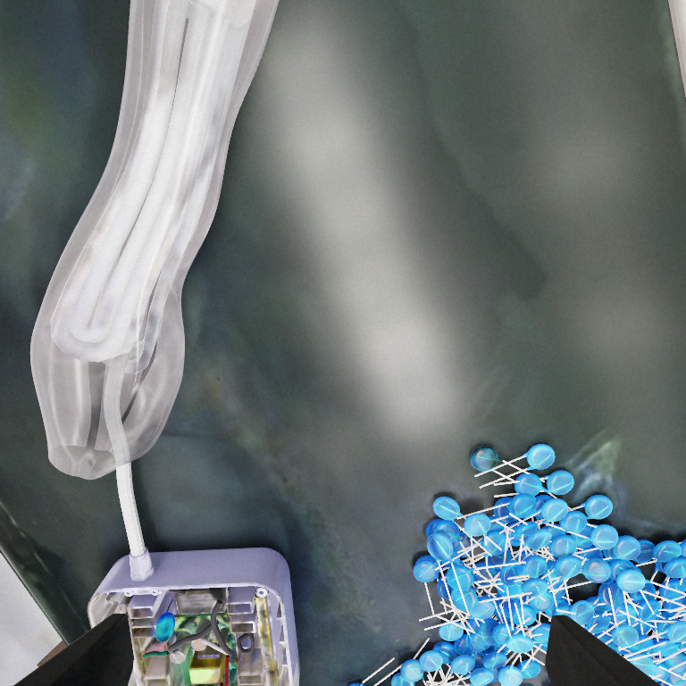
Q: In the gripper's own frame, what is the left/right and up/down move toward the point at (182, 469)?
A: 81 mm left and 41 mm down
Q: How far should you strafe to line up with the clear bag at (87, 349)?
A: 102 mm left
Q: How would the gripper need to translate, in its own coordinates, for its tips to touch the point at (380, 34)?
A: 16 mm right, 155 mm up and 137 mm forward
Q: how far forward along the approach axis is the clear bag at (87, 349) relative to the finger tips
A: 104 mm
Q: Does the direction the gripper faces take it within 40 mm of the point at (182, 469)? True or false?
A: false
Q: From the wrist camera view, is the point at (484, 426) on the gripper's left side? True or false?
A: false
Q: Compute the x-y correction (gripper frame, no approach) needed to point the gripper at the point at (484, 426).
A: 71 mm right and 16 mm down
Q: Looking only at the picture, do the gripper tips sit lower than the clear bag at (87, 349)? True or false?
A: true
